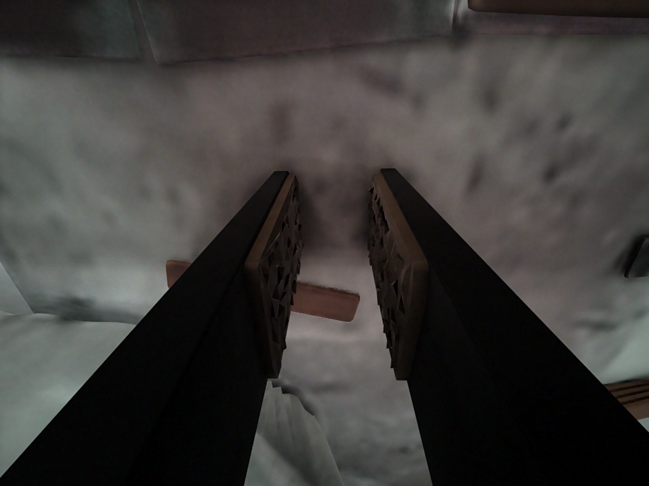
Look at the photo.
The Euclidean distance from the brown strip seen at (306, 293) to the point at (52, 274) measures 0.088 m.
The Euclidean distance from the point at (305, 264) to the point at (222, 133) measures 0.045 m.
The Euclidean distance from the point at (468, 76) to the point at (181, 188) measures 0.079 m.
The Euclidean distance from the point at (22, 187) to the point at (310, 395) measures 0.126 m.
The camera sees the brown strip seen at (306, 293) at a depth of 0.096 m.
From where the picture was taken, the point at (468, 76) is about 0.065 m away.
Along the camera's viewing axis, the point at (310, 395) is 0.128 m out.
